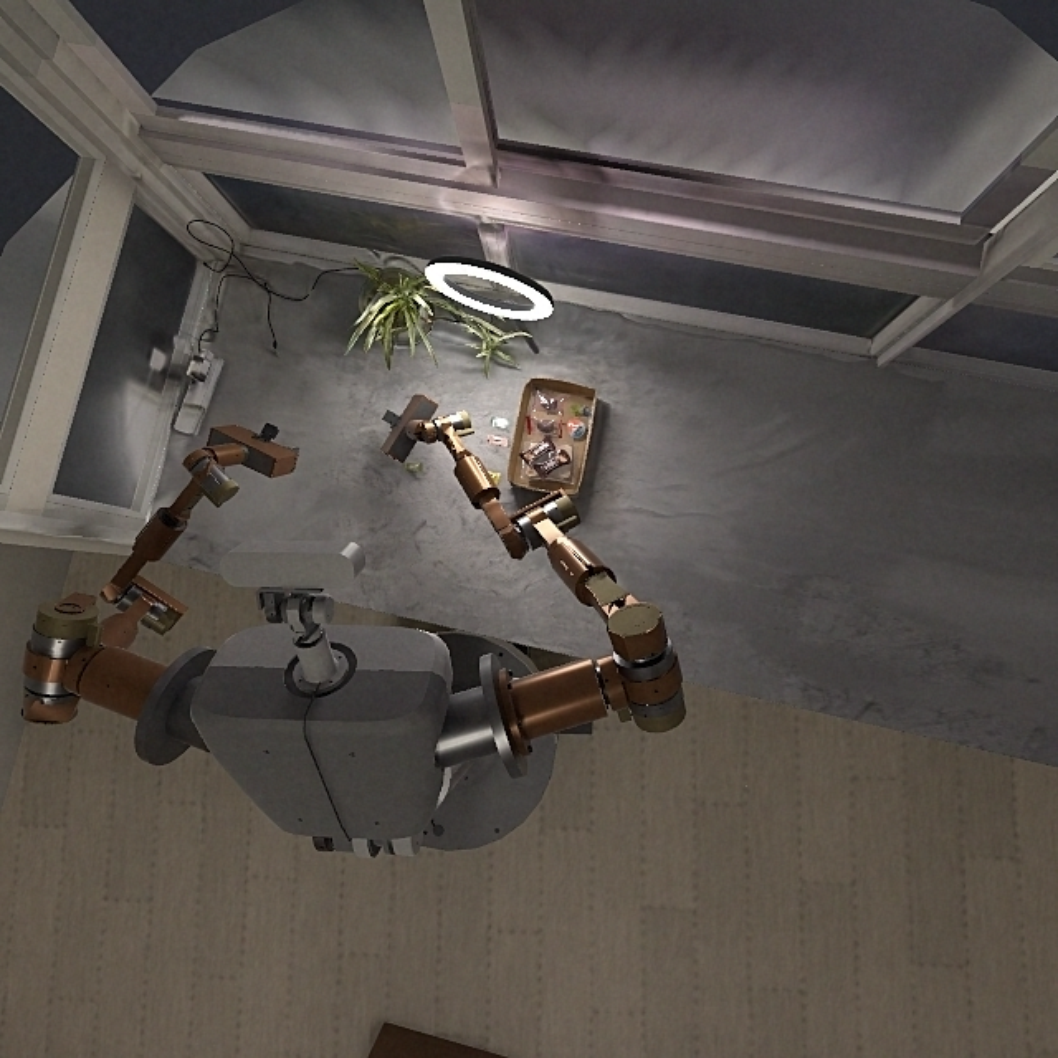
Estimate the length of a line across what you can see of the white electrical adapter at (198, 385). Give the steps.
True span ≈ 21.2 cm
Endpoints: (181, 431), (211, 352)
Span in pixels = sqrt((211 - 181)^2 + (431 - 352)^2) = 85 px
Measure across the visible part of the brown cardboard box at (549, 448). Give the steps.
True span ≈ 26.7 cm
Endpoints: (541, 490), (562, 380)
Span in pixels = sqrt((562 - 541)^2 + (490 - 380)^2) = 112 px
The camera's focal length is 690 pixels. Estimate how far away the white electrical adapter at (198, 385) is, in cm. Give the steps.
Distance = focal length * true span / span in pixels = 690 * 21.2 / 85 = 172.1 cm
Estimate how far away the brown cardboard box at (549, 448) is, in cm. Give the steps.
Distance = focal length * true span / span in pixels = 690 * 26.7 / 112 = 164.5 cm
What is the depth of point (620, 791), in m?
2.04
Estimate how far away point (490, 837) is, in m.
1.72
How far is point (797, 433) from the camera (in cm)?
163.5
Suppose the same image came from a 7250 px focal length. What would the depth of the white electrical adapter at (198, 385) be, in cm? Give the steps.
Distance = focal length * true span / span in pixels = 7250 * 21.2 / 85 = 1808.2 cm
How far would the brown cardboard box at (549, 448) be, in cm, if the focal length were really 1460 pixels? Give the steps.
Distance = focal length * true span / span in pixels = 1460 * 26.7 / 112 = 348.1 cm
